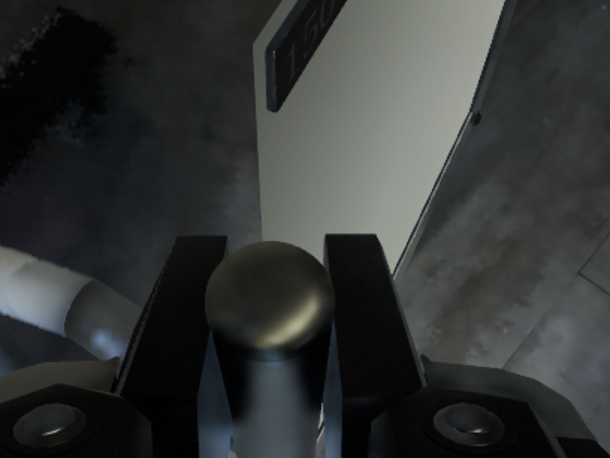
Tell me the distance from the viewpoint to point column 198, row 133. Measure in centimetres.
Somewhere near 13.8 centimetres.
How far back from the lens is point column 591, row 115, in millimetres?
About 1061 millimetres.
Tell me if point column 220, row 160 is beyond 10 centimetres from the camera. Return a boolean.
True
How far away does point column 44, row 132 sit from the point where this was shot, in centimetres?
Depth: 9.2 centimetres.
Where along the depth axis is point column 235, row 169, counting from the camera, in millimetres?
Depth: 165 millimetres.
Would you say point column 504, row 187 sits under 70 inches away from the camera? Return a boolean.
True
